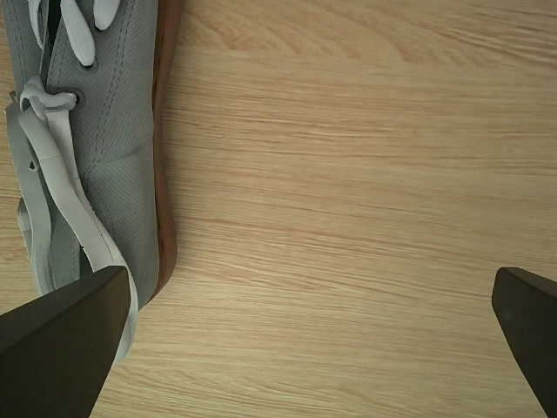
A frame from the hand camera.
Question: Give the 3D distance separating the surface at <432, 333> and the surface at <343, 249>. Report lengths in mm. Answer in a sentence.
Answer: A straight line from the surface at <432, 333> to the surface at <343, 249> would be 76 mm long.

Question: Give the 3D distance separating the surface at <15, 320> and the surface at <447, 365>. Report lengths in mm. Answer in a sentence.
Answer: A straight line from the surface at <15, 320> to the surface at <447, 365> would be 266 mm long.

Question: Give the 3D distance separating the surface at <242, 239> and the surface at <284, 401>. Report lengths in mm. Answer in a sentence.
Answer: A straight line from the surface at <242, 239> to the surface at <284, 401> would be 111 mm long.

